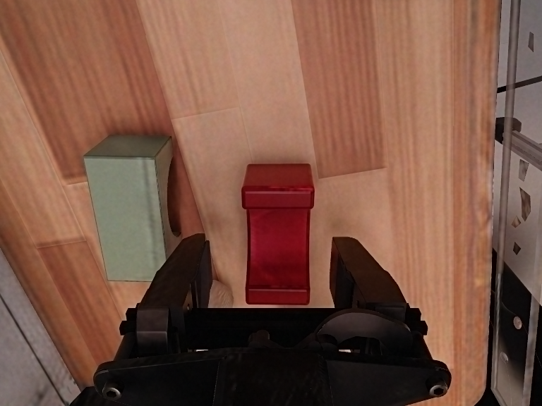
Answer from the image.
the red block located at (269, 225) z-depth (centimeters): 19.4
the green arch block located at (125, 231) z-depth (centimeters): 17.7
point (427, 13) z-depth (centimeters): 16.3
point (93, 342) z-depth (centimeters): 24.5
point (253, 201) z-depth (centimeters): 16.9
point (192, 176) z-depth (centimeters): 19.7
